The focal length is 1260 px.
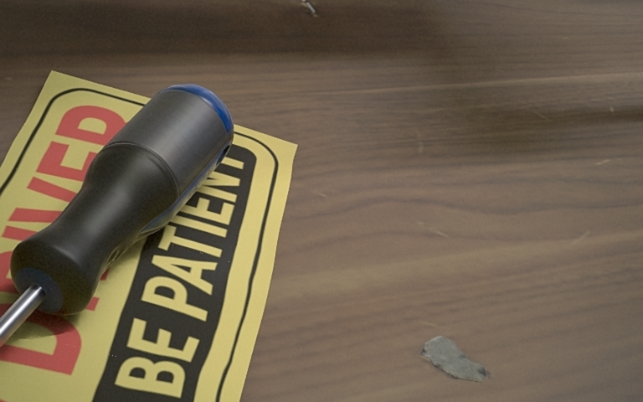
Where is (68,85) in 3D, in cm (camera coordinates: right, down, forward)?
(-9.9, -4.5, 49.1)

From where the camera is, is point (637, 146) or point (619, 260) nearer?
point (619, 260)

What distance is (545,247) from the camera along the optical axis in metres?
0.488

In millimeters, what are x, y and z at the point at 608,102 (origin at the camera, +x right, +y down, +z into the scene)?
(134, -46, 587)

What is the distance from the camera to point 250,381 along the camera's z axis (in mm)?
398

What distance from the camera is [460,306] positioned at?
0.449m

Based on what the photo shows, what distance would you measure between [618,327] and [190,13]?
0.237 meters

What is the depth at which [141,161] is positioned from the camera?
41.6 cm

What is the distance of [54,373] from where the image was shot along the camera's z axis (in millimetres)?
375

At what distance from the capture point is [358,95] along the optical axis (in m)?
0.543

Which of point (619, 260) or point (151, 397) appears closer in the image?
point (151, 397)

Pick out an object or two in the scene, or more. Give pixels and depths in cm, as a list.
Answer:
- screwdriver [106, 207]: 40.3 cm

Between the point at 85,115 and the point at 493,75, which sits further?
the point at 493,75

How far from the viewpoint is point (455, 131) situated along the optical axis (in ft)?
1.764

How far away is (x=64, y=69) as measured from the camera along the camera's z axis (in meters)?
0.509

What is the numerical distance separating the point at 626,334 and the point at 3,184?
230 mm

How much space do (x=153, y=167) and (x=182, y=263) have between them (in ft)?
0.116

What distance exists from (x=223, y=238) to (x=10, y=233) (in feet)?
0.242
